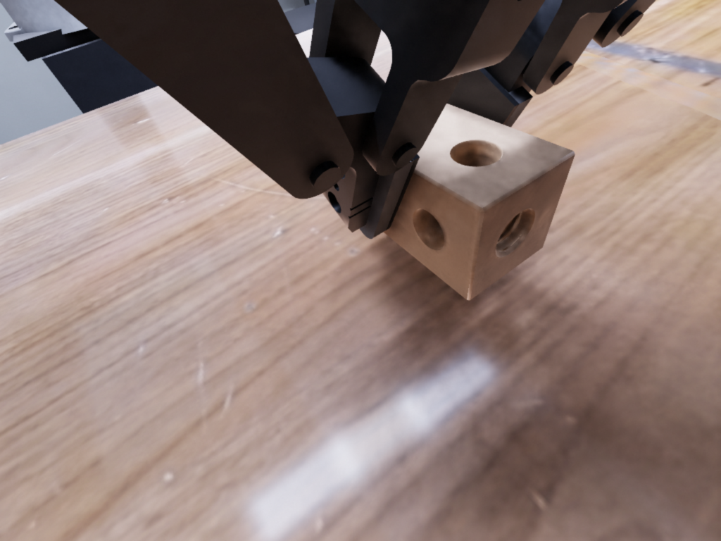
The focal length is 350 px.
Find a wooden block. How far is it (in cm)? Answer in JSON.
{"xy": [469, 205], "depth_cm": 7.0}
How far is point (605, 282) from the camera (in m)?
0.117
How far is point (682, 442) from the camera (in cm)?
8.6
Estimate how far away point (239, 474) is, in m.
0.095
